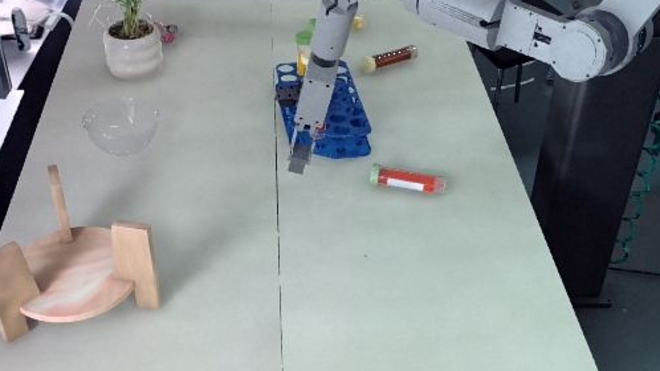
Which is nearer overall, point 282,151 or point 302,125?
point 302,125

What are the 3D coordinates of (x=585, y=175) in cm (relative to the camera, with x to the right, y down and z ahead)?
(44.5, -1.7, 146.9)

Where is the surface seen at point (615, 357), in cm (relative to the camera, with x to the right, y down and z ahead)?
(52.3, 31.5, 155.0)

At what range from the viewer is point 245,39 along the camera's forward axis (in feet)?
5.68

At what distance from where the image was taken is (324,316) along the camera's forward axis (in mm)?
1129

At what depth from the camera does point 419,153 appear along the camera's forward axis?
142.6 centimetres

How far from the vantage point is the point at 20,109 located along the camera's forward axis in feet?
7.31

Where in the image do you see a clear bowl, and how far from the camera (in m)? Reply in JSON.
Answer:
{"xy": [126, 121], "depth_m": 1.456}

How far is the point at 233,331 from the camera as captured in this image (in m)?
1.10

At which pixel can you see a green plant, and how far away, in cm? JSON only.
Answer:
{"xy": [141, 52], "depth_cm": 156.3}

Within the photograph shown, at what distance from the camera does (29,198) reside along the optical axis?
1.31m

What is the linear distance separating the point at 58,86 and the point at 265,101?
15.07 inches

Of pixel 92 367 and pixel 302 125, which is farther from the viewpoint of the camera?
pixel 302 125

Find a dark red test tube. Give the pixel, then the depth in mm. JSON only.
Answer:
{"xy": [388, 57], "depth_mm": 1632}

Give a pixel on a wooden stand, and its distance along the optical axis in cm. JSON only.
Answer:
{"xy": [53, 270], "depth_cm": 111.9}

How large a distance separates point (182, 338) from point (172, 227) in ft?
0.73

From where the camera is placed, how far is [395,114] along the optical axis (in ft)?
4.98

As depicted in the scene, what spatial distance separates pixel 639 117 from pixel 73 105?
979mm

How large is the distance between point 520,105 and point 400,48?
4.784ft

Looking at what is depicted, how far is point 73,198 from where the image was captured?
131.6 cm

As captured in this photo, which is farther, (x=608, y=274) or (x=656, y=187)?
(x=656, y=187)
